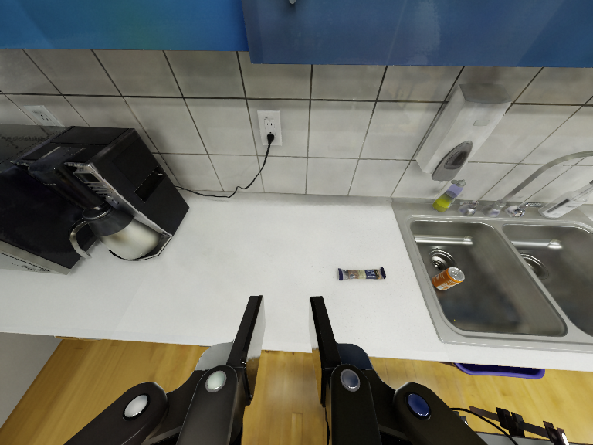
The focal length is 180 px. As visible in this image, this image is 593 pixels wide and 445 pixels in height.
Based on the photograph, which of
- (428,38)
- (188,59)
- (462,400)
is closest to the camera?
(428,38)

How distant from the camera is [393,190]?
846 mm

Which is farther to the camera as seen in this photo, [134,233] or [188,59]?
[134,233]

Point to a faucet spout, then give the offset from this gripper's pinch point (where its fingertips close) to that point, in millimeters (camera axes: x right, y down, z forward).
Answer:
[584,154], offset (878, -253, 457)

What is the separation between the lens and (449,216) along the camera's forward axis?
80.7 centimetres

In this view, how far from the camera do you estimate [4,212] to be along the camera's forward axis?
1.603ft

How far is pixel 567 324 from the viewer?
0.56 meters

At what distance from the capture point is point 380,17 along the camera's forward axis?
0.614ft

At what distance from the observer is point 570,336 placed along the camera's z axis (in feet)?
1.78

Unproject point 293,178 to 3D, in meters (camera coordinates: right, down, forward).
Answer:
(-0.012, -0.194, 0.824)

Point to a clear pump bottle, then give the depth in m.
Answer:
(574, 202), 0.718 m

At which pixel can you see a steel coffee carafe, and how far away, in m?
(128, 230), 0.611 m

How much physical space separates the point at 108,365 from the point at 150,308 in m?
1.15

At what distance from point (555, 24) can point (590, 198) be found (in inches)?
48.60

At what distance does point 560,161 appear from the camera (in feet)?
1.96

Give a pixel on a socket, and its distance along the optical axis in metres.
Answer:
[273, 124], 0.634 metres

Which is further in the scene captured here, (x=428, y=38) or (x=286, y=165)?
(x=286, y=165)

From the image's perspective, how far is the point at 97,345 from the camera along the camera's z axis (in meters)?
1.25

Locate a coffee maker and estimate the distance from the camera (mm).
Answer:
(127, 161), 537 mm

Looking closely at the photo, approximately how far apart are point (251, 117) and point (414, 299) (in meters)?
0.81

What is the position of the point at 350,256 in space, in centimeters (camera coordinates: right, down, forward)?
(20.2, 12.9, 69.4)

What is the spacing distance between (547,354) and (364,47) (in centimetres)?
88.9

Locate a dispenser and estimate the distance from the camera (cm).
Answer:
(455, 163), 59.8 cm
